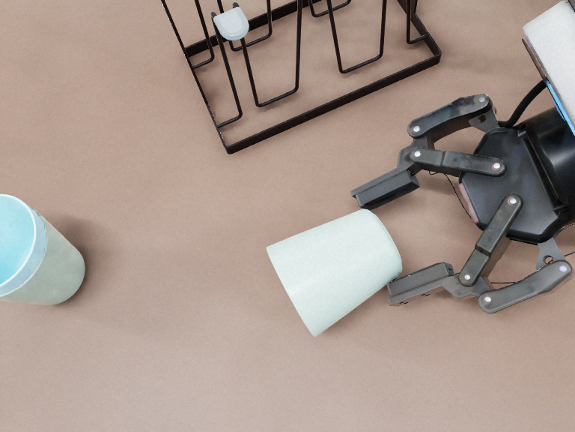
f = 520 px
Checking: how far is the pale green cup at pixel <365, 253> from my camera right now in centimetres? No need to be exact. 37 centimetres
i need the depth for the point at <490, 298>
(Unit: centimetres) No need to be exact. 33 centimetres
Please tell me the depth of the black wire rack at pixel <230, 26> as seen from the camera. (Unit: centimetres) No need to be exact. 36 centimetres
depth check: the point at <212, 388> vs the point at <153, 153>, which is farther the point at <153, 153>
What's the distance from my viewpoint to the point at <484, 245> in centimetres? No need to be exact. 34 centimetres
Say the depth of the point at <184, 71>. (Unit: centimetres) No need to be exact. 54 centimetres
